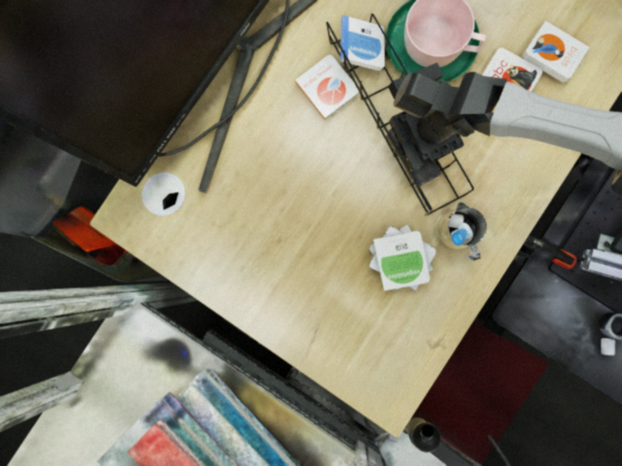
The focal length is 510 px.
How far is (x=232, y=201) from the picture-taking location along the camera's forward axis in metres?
1.043

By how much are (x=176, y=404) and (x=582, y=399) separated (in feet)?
4.480

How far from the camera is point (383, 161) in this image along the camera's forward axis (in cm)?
103.3

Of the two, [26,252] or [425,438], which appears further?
[26,252]

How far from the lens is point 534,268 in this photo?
1.046m

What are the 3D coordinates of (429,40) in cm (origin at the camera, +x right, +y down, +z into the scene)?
(23.9, -38.8, 103.5)

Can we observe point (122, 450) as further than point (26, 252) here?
No

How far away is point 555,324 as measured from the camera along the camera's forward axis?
1035 mm

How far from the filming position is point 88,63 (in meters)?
0.749

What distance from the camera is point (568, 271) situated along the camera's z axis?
1028 millimetres

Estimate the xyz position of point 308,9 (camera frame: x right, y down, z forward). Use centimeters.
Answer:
(-0.4, -46.4, 106.6)

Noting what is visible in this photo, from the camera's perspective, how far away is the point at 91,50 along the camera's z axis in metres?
0.741

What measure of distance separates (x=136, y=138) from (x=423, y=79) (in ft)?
1.660

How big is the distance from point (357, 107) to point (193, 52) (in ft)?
1.105

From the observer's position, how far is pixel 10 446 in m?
1.784

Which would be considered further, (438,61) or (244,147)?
(244,147)

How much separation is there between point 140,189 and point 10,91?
1.299 feet

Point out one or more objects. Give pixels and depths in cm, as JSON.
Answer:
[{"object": "black wire rack", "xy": [379, 127], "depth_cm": 98.6}, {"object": "pink cup", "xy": [439, 25], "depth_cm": 103.7}, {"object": "white board book", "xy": [331, 82], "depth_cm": 103.6}]
